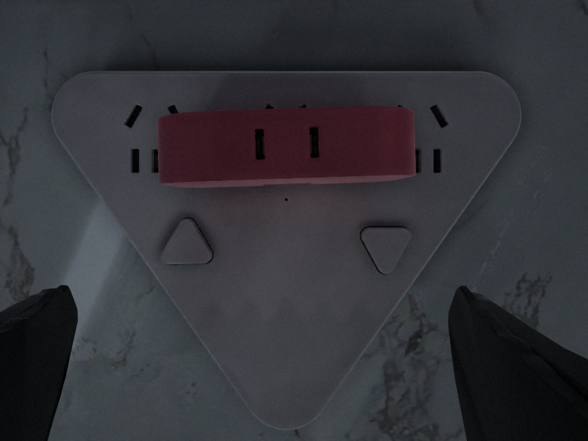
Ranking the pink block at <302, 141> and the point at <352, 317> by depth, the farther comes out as the point at <352, 317>.
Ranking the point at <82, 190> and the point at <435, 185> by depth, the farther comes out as the point at <82, 190>.
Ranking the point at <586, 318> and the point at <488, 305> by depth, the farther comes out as the point at <586, 318>.
